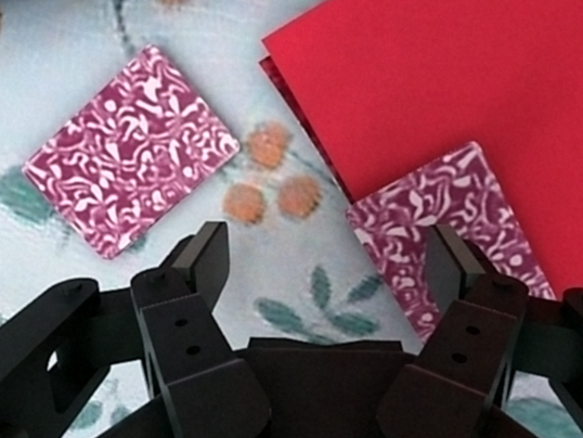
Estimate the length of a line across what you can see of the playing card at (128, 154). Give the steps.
Actual span ≈ 5.7 cm
Opposite edges: (86, 105), (172, 206)
Span in the image = √((172 - 86)² + (206 - 105)²) = 133 px
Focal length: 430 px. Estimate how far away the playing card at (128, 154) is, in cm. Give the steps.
Depth = focal length × actual span / span in the image = 430 × 5.7 / 133 = 18.4 cm
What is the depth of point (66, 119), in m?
0.193
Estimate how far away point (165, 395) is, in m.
0.067
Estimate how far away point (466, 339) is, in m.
0.077
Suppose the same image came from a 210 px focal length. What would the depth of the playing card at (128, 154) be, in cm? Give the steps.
Depth = focal length × actual span / span in the image = 210 × 5.7 / 133 = 9.0 cm
